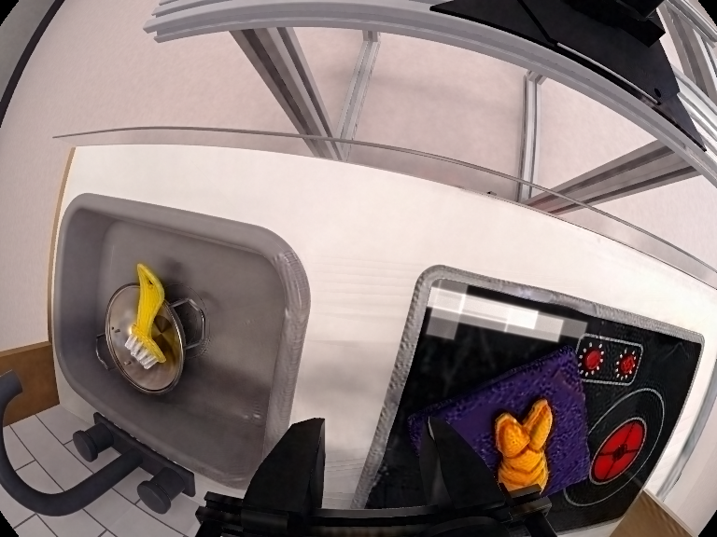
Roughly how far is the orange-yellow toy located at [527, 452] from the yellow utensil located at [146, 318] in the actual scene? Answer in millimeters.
264 millimeters
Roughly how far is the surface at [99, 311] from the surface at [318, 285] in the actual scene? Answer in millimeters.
251 millimeters
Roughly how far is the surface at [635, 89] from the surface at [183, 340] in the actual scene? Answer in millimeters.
327 millimeters
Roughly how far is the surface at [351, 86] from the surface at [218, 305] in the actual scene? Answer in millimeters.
643 millimeters
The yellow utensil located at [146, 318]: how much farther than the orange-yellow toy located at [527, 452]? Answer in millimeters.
72 millimeters
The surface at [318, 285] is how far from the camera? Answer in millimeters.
153 millimeters
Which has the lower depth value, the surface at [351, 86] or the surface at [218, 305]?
The surface at [218, 305]
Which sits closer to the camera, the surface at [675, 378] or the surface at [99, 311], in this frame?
The surface at [675, 378]
